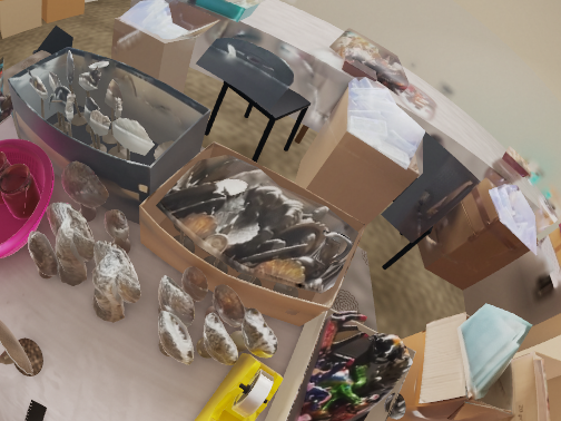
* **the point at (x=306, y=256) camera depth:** 55 centimetres
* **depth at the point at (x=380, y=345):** 52 centimetres
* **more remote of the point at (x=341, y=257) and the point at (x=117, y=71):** the point at (x=117, y=71)
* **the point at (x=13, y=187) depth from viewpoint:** 46 centimetres
